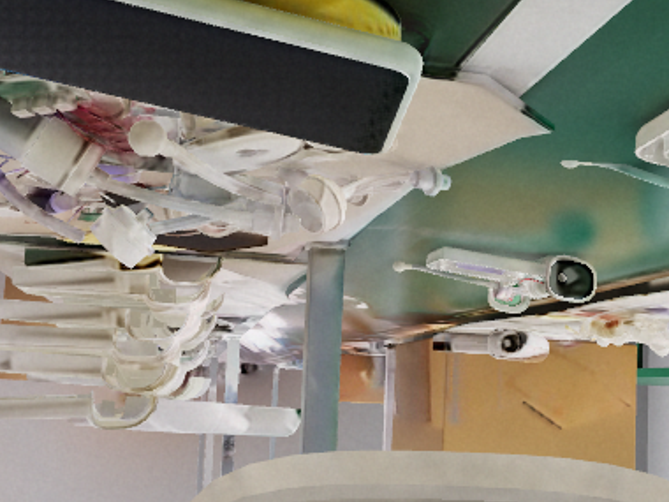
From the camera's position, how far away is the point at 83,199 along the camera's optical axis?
2.529 ft

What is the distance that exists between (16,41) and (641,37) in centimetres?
25.3

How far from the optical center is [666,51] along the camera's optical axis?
1.502ft

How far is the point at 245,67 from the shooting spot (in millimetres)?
348

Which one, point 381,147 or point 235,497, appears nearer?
point 235,497

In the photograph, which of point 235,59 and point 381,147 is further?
point 381,147

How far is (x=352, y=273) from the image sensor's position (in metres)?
1.427

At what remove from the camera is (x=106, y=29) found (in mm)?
343

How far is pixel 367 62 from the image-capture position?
0.328m

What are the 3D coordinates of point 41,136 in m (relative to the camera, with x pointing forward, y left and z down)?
(0.465, 0.124, -0.049)

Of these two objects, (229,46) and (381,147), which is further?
(381,147)

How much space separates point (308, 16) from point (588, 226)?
64.5 centimetres

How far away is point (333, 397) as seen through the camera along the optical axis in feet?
3.104

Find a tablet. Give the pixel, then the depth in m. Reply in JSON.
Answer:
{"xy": [53, 41], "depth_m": 0.359}

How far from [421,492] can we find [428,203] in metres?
0.788

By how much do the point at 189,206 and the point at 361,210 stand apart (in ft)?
0.892

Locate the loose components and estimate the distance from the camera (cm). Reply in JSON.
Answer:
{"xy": [95, 127], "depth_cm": 50.7}

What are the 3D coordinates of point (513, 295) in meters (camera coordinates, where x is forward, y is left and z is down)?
(1.297, -0.224, 0.055)

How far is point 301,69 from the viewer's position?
1.119 feet
